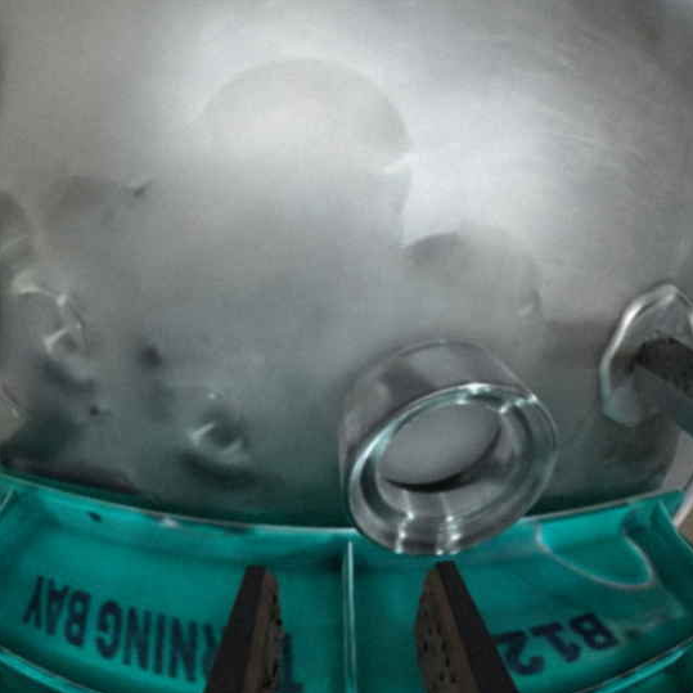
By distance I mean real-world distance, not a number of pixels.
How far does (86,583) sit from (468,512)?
0.158 metres

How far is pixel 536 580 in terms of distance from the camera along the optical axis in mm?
132

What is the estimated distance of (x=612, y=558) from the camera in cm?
13.6

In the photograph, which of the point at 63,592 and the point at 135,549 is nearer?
the point at 63,592

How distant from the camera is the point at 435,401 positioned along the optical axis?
113 mm

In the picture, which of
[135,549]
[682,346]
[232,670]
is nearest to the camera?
[232,670]

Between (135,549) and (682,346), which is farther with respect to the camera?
(135,549)

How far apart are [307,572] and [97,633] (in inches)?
3.54

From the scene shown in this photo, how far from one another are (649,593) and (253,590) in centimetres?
17.2

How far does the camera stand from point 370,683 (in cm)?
9.1

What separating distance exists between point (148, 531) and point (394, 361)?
129 mm

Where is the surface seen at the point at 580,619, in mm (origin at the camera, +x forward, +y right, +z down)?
(107, 95, 109)

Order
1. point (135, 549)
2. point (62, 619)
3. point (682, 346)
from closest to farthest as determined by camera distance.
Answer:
point (62, 619)
point (682, 346)
point (135, 549)

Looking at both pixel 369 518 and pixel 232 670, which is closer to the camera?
pixel 232 670

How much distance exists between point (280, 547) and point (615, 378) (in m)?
0.163

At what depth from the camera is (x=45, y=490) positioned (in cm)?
14.1

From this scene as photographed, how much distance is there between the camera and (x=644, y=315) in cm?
13.4

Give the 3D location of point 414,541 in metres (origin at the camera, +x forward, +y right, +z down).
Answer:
(0.129, 0.026, 0.073)

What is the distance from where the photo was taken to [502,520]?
128 millimetres

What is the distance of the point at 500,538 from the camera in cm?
14.8

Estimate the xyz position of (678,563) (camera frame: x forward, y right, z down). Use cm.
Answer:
(11.9, 16.6, 10.8)

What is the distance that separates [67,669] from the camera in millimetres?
72

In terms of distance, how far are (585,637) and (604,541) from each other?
65mm
